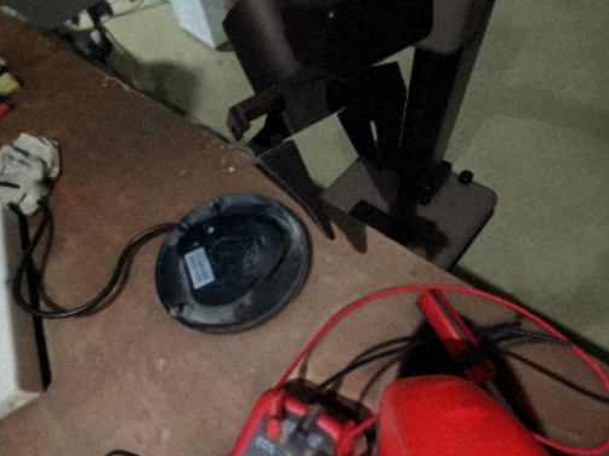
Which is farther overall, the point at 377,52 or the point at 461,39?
the point at 461,39

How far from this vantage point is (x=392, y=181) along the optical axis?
225mm

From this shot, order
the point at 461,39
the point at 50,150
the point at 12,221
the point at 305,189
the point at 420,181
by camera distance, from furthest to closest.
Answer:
the point at 420,181 > the point at 461,39 > the point at 50,150 > the point at 12,221 > the point at 305,189

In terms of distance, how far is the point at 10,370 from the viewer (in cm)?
27.6

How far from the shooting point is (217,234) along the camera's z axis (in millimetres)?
339

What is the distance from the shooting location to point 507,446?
0.263 ft

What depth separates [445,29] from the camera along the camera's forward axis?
0.522 meters

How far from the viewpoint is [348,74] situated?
0.387 ft

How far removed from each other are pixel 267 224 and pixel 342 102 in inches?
6.83

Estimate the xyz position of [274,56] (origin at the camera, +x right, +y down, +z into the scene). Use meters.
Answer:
(-0.016, -0.093, 0.184)

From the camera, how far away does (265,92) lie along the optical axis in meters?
0.178

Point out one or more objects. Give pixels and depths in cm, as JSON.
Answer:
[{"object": "black power cord", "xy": [15, 285], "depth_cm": 32.8}, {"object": "red multimeter", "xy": [311, 426], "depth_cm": 21.4}]

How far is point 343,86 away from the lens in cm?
19.0

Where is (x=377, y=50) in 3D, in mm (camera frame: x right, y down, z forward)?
(25, -61, 118)

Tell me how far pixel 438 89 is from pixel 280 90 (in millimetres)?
668

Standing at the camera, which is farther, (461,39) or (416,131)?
(416,131)

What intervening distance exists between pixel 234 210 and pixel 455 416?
308mm

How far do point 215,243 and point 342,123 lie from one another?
0.172m
